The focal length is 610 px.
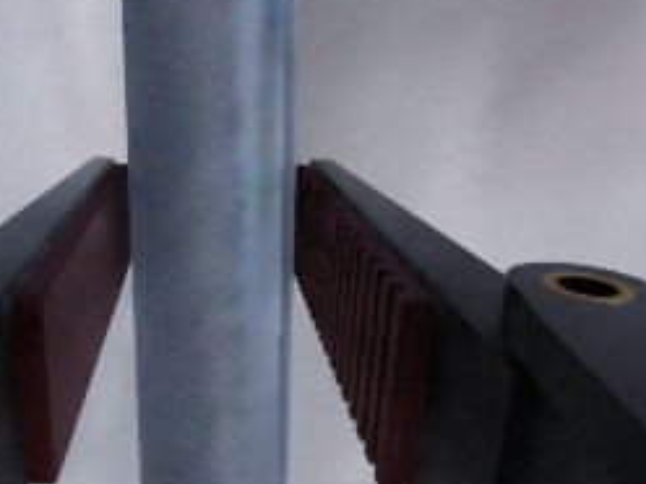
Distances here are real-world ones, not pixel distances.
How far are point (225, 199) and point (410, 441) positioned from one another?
0.175 ft

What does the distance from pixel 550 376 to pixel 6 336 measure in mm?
43

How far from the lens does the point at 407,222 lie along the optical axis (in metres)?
0.08

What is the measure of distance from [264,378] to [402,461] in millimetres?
58

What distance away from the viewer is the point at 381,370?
0.07 meters

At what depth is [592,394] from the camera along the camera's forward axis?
0.04 m

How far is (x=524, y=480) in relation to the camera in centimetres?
4.8

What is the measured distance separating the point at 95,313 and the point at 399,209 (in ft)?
0.15

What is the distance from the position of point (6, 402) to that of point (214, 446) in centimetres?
7.0

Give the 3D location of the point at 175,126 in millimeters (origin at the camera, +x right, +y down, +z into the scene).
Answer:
(-24, -19, 97)

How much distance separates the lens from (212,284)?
10.6 cm

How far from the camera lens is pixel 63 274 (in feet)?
0.20

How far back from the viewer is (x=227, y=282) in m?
0.11

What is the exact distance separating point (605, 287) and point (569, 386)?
0.01 metres

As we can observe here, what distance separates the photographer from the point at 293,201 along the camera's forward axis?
0.12 m

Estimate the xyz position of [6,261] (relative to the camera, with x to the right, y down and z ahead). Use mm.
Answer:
(-32, 2, 57)

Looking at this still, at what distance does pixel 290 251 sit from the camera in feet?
0.40

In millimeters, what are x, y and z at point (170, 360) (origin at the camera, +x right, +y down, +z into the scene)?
(-29, 22, 110)
